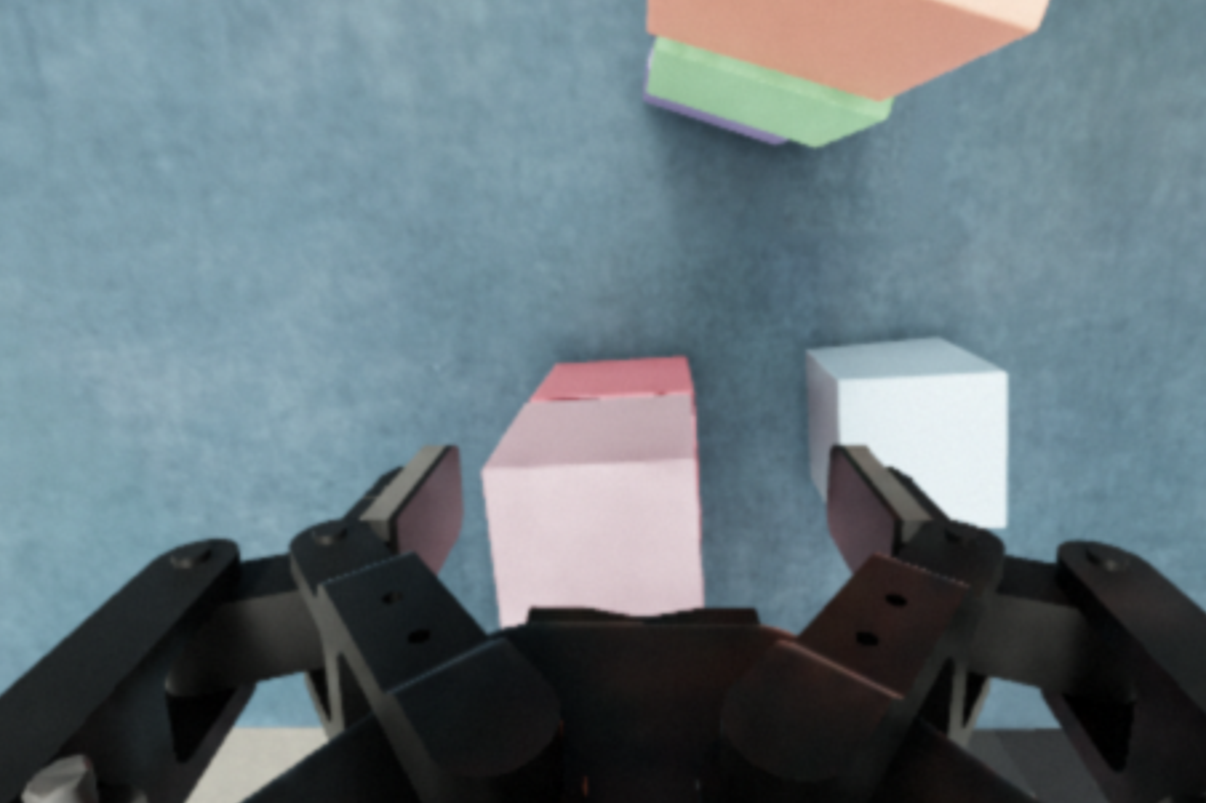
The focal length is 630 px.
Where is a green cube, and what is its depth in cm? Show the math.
Position in the image: (684, 70)
Endpoints: (651, 69), (866, 125)
Size in the image = sqrt((866 - 651)^2 + (125 - 69)^2) = 222 px
True size ≈ 6.9 cm
Depth = focal length * true size / size in the image = 630 * 6.9 / 222 = 19.6 cm
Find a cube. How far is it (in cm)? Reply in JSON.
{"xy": [596, 374], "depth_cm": 30.6}
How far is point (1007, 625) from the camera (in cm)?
9.4
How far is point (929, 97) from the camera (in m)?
0.31
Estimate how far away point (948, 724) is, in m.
0.08
